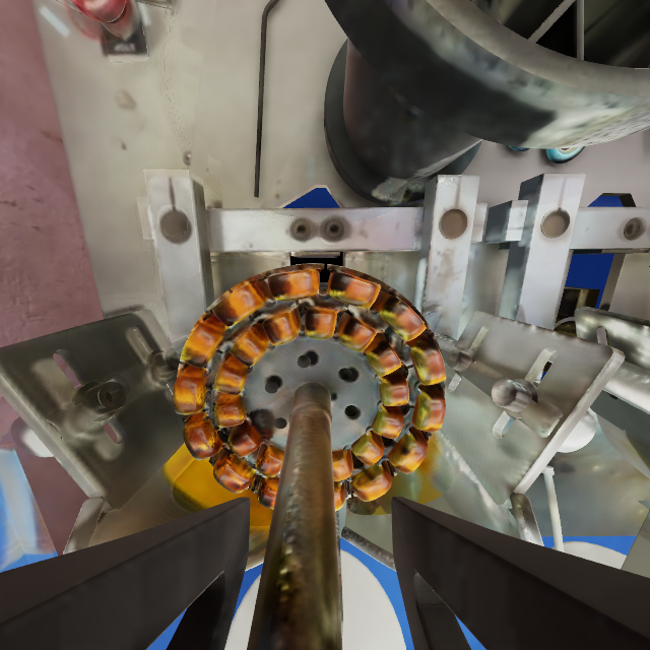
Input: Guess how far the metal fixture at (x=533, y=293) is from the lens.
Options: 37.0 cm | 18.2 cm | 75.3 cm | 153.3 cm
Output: 18.2 cm
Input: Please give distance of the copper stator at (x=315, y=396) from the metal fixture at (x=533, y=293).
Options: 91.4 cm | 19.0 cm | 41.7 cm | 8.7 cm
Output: 19.0 cm
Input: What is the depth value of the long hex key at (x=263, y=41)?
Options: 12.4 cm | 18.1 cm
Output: 18.1 cm
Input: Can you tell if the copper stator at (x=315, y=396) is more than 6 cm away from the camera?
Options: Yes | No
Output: Yes
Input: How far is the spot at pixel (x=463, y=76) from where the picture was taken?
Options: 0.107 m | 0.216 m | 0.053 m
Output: 0.053 m
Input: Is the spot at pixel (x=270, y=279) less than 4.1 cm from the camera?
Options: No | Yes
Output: No
